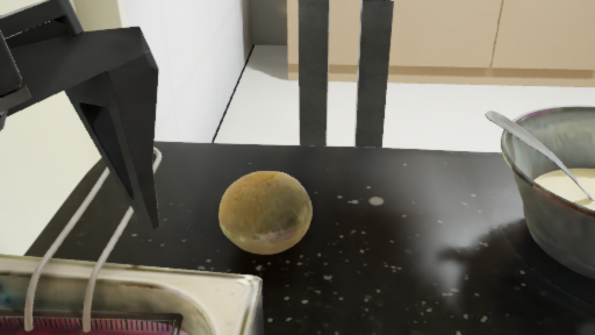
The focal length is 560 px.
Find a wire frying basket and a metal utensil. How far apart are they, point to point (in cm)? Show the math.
Wire frying basket: pixel (28, 322), depth: about 27.1 cm
Metal utensil: pixel (510, 129), depth: about 49.4 cm
Offset across the image: about 33.5 cm
Depth offset = 49.4 - 27.1 = 22.3 cm
Straight-line distance = sqrt(offset across the image^2 + depth offset^2) = sqrt(33.5^2 + 22.3^2) = 40.2 cm
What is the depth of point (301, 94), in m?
0.903
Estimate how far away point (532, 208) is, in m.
0.457
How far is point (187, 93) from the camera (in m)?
1.955
